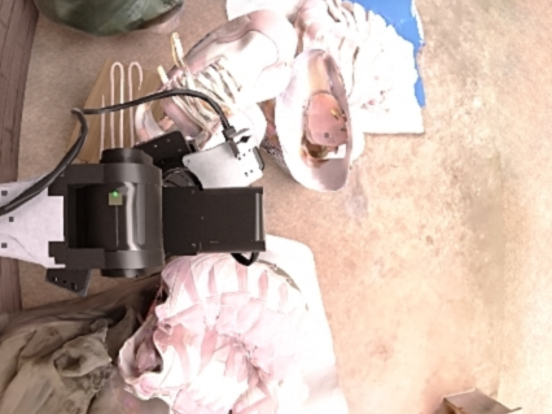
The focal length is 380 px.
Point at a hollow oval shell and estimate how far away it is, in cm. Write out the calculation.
Location: (318, 75)
Edges: (300, 53), (328, 191)
Size in pixels = sqrt((328 - 300)^2 + (191 - 53)^2) = 141 px
True size: about 26.1 cm
Depth = focal length * true size / size in pixels = 380 * 26.1 / 141 = 70.3 cm
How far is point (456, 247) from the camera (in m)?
1.233
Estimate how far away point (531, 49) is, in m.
1.561
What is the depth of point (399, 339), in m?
1.124
